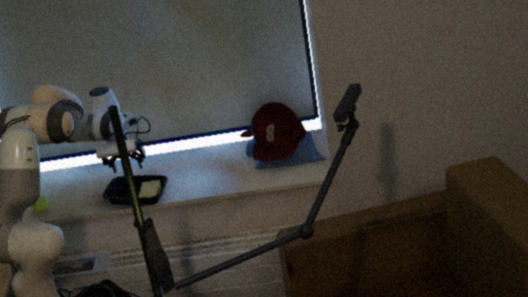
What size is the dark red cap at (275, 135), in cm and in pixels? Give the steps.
Physical size ~ 19.9 cm
Opposite edges: (252, 119), (295, 149)
Size in pixels = sqrt((295 - 252)**2 + (149 - 119)**2) = 52 px
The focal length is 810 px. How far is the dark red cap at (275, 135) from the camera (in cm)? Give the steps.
Depth = focal length * physical size / size in pixels = 810 * 19.9 / 52 = 310.0 cm
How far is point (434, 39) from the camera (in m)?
2.56
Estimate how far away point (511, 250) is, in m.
2.26
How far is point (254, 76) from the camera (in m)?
3.04
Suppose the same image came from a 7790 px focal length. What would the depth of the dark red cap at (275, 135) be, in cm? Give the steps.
Depth = focal length * physical size / size in pixels = 7790 * 19.9 / 52 = 2981.2 cm
